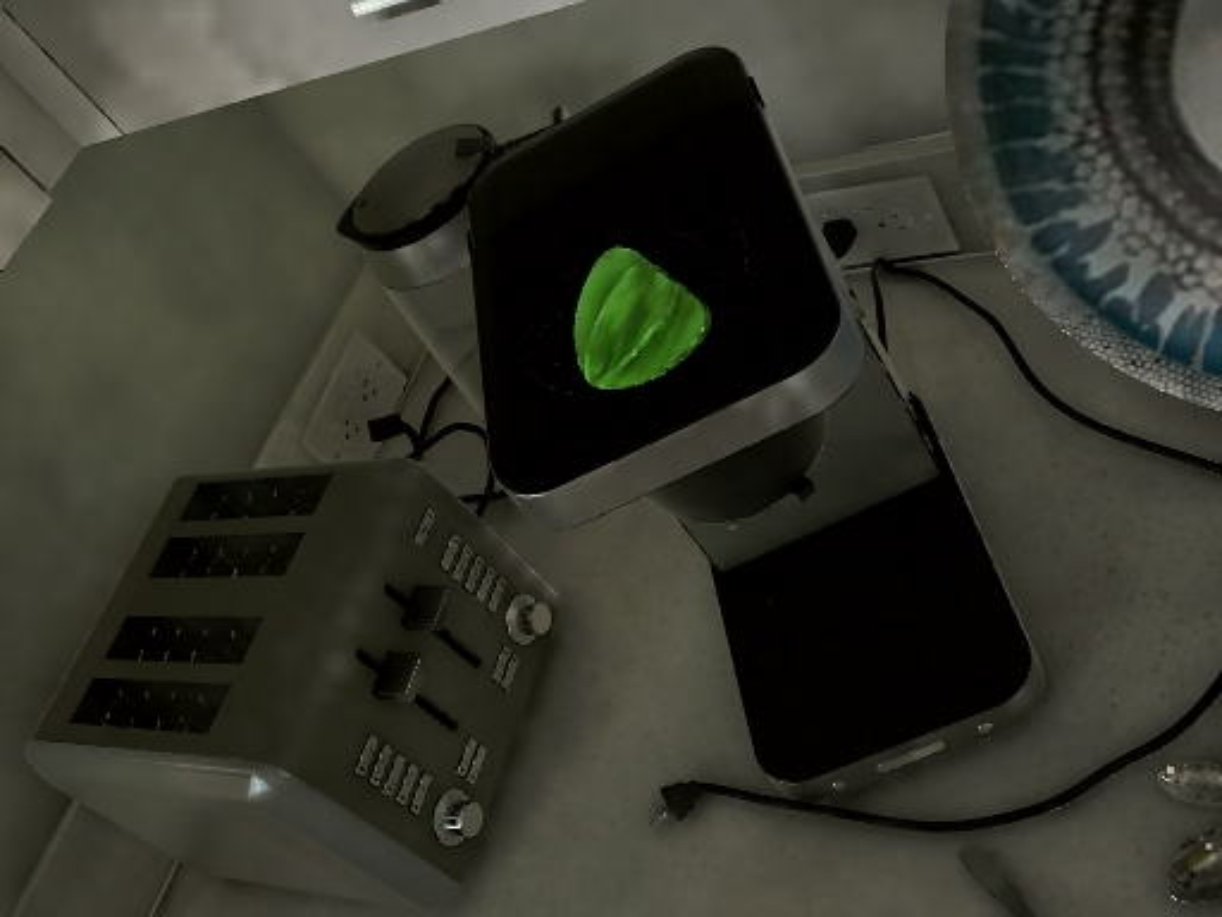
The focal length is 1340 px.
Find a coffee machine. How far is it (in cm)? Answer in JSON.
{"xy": [879, 552], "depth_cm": 85.4}
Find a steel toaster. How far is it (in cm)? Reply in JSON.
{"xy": [239, 710], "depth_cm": 81.4}
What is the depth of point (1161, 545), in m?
0.804
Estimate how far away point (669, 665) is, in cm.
93.2
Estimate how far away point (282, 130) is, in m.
1.183
